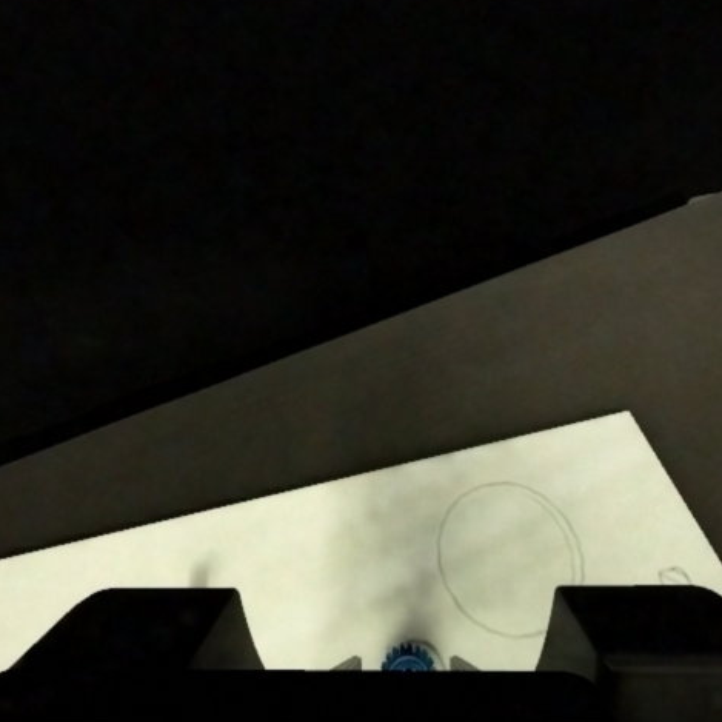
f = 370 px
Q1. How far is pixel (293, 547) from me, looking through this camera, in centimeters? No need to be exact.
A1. 18 cm

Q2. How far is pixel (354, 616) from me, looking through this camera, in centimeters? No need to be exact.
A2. 16 cm

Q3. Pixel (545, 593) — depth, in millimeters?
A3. 152 mm

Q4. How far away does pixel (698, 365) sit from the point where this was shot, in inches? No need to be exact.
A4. 8 in

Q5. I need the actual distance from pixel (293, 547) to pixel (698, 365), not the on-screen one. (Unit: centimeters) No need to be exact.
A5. 25 cm

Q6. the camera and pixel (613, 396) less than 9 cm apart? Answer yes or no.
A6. No

